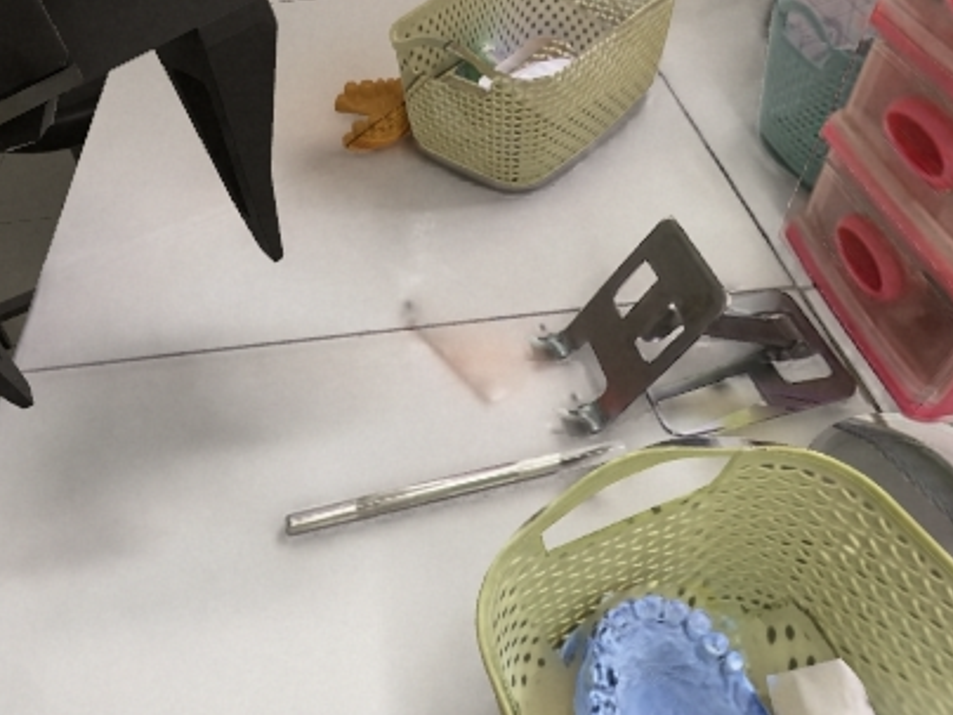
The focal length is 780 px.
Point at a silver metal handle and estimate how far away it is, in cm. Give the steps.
Pixel: (326, 517)
Edge pixels: (285, 525), (624, 448)
Size in the image = sqrt((624 - 285)^2 + (525 - 448)^2) = 348 px
Real size ≈ 14.3 cm
Distance = focal length * real size / size in the image = 780 * 14.3 / 348 = 32.1 cm
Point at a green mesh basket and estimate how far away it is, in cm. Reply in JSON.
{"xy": [491, 24], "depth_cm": 50.7}
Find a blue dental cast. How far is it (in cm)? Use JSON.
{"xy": [642, 640], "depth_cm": 25.5}
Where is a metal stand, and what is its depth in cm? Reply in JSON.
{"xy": [673, 303], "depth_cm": 32.1}
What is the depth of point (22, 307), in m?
1.42
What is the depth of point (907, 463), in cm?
31.4
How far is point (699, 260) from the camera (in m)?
0.32
